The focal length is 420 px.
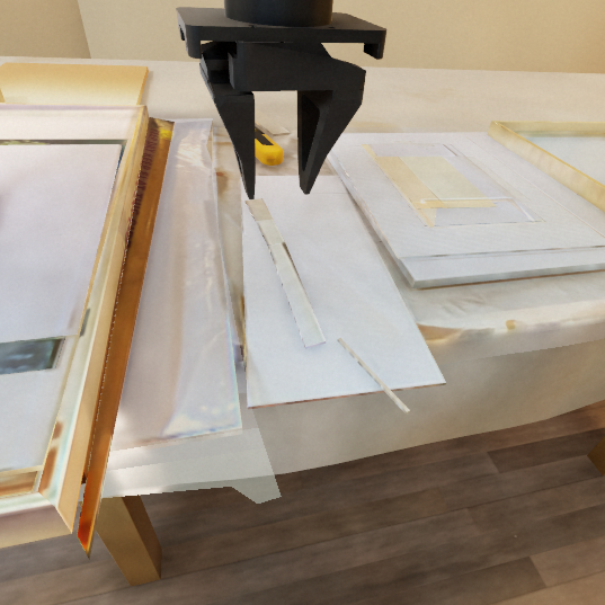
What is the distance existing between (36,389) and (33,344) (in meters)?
0.031

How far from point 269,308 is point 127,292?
87mm

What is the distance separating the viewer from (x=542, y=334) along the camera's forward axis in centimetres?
28.1

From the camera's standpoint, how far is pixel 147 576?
860mm

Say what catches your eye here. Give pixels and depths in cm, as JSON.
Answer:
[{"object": "clear plastic sheet", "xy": [161, 445], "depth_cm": 18.6}, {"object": "small mat", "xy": [412, 210], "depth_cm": 36.9}]

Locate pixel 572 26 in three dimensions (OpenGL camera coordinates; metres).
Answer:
(0.808, 0.824, -1.208)

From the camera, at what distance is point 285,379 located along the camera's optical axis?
0.225 meters

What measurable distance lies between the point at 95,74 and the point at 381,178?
534mm

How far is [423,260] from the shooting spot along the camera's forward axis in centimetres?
31.2

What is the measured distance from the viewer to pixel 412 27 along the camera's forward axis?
1124 mm

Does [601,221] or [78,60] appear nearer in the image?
[601,221]

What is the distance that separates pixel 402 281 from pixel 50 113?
45.2 centimetres

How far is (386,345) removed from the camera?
0.814 feet

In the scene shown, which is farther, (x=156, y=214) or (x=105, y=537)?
(x=105, y=537)

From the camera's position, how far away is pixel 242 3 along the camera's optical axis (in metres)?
0.199

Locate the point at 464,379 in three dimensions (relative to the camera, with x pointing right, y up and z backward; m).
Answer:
(0.118, -0.055, -0.300)

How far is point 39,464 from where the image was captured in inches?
6.33

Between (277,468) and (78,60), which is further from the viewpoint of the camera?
(78,60)
